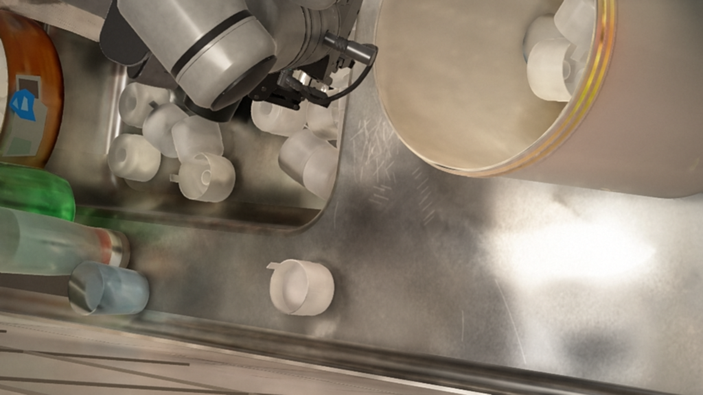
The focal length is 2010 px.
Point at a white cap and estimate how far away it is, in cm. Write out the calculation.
Position in the image: (202, 185)
Edge pixels: (186, 197), (226, 159)
Span in pixels = sqrt((226 - 186)^2 + (197 - 159)^2) = 55 px
Actual span ≈ 6.2 cm
Distance from the camera = focal length * actual span / span in pixels = 2010 * 6.2 / 55 = 226.6 cm
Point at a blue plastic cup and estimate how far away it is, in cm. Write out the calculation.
Position in the image: (115, 282)
Edge pixels: (68, 287), (148, 287)
Span in pixels = 148 - 68 = 80 px
Actual span ≈ 8.6 cm
Distance from the camera = focal length * actual span / span in pixels = 2010 * 8.6 / 80 = 216.1 cm
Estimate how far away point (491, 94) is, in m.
1.689
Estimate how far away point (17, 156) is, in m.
2.258
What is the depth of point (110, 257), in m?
2.163
